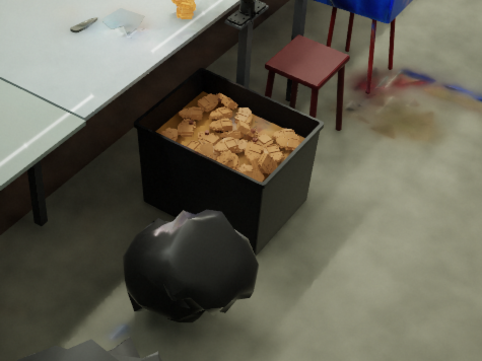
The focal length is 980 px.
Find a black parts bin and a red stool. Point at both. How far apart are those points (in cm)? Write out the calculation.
Black parts bin: at (271, 152), depth ≈ 399.4 cm
Red stool: at (325, 63), depth ≈ 439.3 cm
Gap across the image ≈ 46.2 cm
Depth gap = 439.3 - 399.4 = 39.9 cm
Total distance = √(gap across the image² + depth gap²) = √(46.2² + 39.9²) = 61.0 cm
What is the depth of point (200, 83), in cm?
429.3
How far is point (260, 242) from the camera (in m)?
4.043
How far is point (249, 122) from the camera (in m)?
4.133
